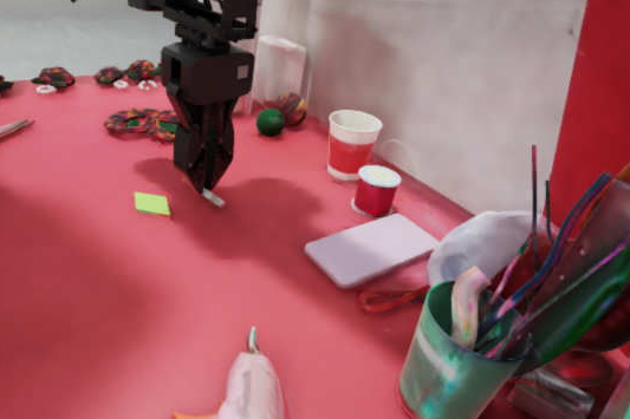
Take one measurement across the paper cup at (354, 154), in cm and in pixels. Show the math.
True span ≈ 10.0 cm
Opposite edges: (353, 181), (356, 111)
Span in the image = sqrt((356 - 353)^2 + (181 - 111)^2) = 70 px
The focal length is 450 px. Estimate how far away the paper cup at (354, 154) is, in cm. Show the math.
Depth = focal length * true span / span in the image = 450 * 10.0 / 70 = 64.3 cm
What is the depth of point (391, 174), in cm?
55.5
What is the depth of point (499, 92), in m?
0.51
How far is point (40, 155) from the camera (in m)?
0.59
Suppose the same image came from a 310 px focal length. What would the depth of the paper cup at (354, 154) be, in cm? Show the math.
Depth = focal length * true span / span in the image = 310 * 10.0 / 70 = 44.3 cm
